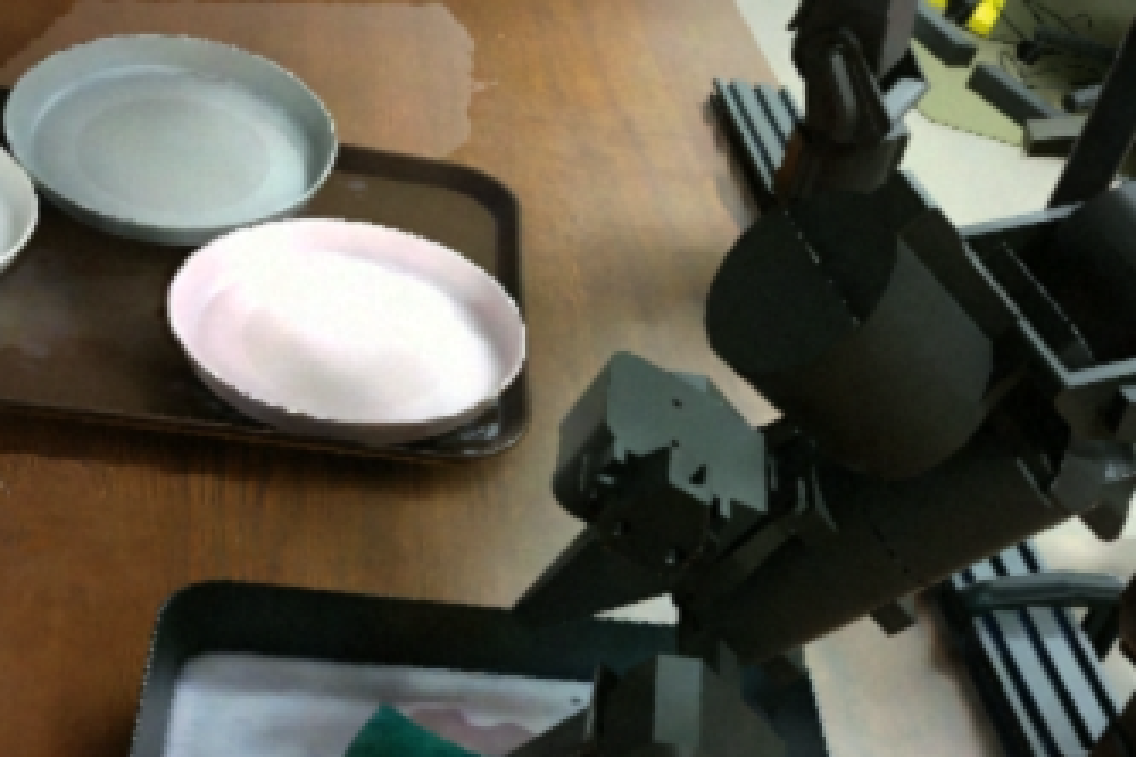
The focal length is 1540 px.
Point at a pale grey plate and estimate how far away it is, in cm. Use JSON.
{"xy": [162, 114], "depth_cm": 93.3}
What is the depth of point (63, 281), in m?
0.812
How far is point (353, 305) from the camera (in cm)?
84.8
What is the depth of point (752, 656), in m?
0.485
